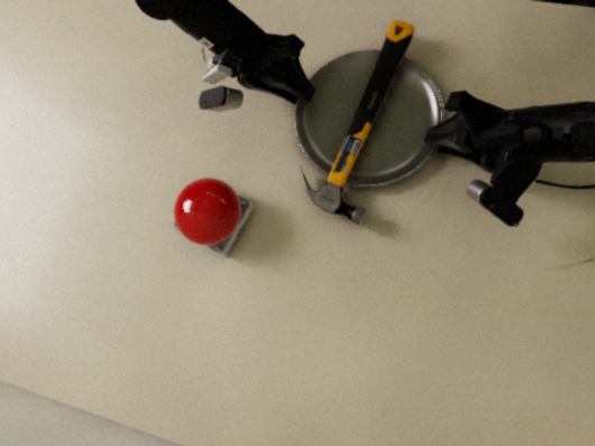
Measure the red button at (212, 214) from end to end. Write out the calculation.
Real size ≈ 9.5 cm
Opposite edges: (178, 194), (239, 230)
Size in the image = √((239 − 178)² + (230 − 194)²) = 71 px
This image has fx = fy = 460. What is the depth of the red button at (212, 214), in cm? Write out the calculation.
Depth = focal length × real size / size in the image = 460 × 9.5 / 71 = 61.5 cm
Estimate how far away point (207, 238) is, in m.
0.594
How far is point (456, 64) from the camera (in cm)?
64.2
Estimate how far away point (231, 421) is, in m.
0.598
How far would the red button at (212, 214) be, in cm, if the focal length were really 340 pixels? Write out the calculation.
Depth = focal length × real size / size in the image = 340 × 9.5 / 71 = 45.5 cm
